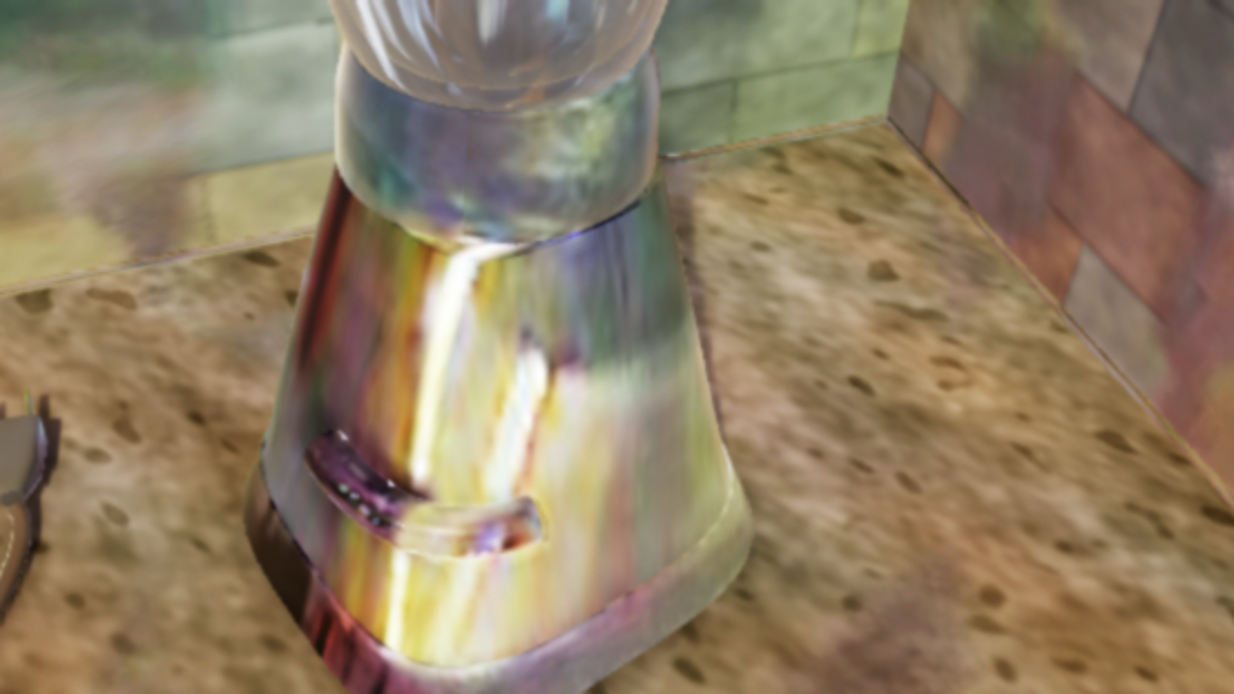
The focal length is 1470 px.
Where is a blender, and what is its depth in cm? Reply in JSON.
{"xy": [476, 315], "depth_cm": 33.4}
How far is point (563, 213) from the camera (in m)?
0.327
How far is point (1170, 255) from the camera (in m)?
0.467
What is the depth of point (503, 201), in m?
0.321
